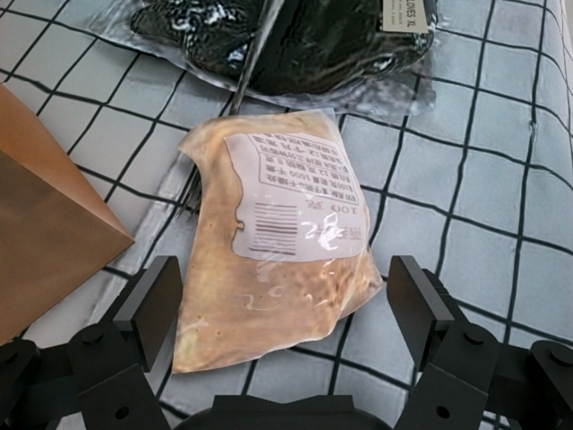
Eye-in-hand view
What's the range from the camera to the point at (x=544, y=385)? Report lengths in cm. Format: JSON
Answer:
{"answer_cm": 7.4}
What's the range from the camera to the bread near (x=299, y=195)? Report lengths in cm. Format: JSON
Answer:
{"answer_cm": 12.4}
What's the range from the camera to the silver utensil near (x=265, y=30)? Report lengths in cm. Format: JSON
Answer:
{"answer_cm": 19.1}
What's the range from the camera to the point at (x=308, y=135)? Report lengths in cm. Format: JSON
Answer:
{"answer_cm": 15.9}
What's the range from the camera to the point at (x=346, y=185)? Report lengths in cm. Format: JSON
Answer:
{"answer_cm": 13.4}
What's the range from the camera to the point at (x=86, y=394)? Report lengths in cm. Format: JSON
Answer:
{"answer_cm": 6.4}
